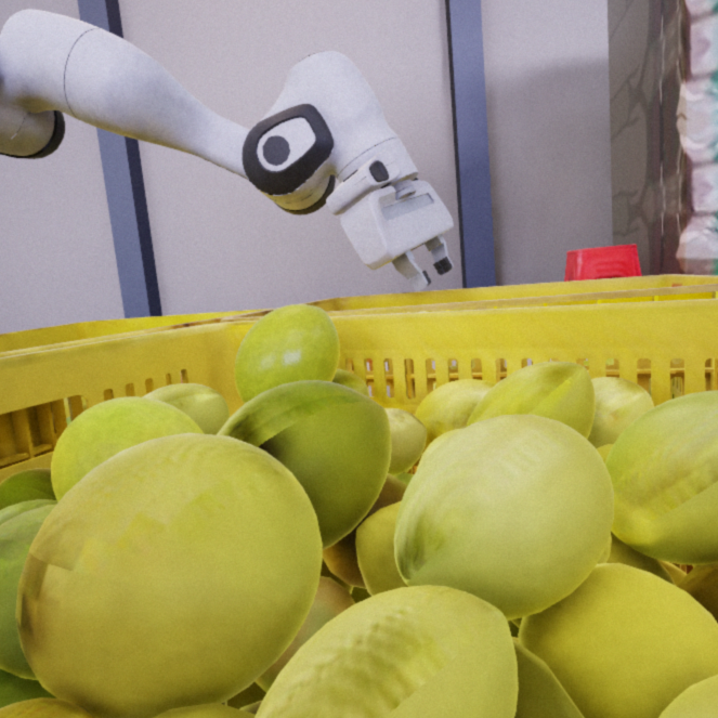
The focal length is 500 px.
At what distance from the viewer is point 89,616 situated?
0.321ft

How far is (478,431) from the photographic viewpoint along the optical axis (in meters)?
0.14

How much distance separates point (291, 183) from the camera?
1.894ft

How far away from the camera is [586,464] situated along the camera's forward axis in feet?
0.43

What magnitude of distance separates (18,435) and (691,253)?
2177mm

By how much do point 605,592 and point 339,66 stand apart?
23.08 inches

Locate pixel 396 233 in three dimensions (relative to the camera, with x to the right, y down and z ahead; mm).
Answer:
(42, -139, 557)

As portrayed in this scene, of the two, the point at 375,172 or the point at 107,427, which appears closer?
the point at 107,427

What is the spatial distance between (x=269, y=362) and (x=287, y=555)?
0.18m

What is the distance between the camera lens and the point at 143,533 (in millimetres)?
103

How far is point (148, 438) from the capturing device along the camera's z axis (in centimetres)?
19.2

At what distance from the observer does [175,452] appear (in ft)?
0.40

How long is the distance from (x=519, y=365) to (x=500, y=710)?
25.3cm

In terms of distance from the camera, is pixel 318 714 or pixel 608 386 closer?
pixel 318 714

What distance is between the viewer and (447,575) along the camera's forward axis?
0.12 meters

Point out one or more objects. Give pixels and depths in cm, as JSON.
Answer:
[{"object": "large lemon", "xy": [209, 584], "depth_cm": 10.2}]

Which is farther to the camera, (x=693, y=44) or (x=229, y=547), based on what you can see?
(x=693, y=44)

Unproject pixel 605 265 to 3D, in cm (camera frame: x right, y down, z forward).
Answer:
(99.8, -37.8, 206.0)
